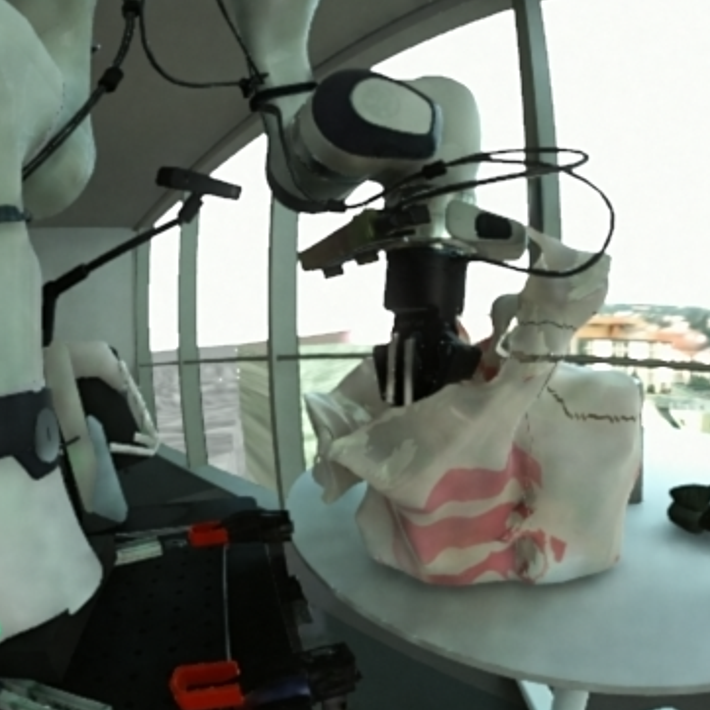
What is the depth value of the white plastic shopping bag near (461,446)? No need to be exact.
=> Around 27 centimeters
Tell me the depth offset from the spot at pixel (442,193) to the spot at pixel (550,426). No need to be exact.
=> Around 7 centimeters
Estimate how far from the lens the spot at pixel (63,658) is. No need to be exact.
=> Around 18 centimeters
Estimate depth: the spot at pixel (491,373). No need to be exact.
=> Around 48 centimeters
Along the viewing direction, how far away is the spot at pixel (393,102)? No need to be exact.
=> Around 30 centimeters
Give me the depth of the spot at pixel (357,581). No need to be exact.
=> Around 35 centimeters
What's the 3D distance the white plastic shopping bag near (461,446) to the spot at pixel (442,193)? No need to be exact.
=> Around 16 centimeters
